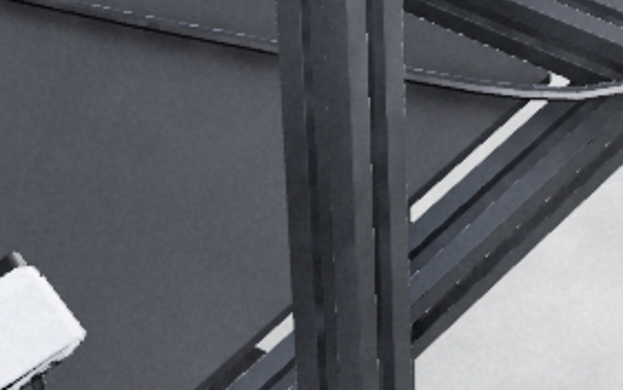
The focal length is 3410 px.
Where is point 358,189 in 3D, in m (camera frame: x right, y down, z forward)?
(0.016, -0.002, 1.144)

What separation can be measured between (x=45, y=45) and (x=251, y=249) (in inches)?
6.53

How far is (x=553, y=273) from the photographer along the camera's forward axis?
2.42 meters

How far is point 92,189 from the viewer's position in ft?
4.53

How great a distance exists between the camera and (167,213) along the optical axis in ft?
4.49

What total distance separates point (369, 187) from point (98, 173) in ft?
0.86

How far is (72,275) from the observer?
1340 mm

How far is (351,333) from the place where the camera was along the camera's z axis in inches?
46.65

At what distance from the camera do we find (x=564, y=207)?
1406 millimetres

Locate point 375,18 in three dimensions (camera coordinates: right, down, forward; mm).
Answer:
(21, -58, 1118)

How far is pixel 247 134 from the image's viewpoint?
140.6cm

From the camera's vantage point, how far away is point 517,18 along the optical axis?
4.707ft

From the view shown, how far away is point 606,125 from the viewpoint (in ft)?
4.63

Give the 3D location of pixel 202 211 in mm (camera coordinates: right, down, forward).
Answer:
(-44, 7, 1368)
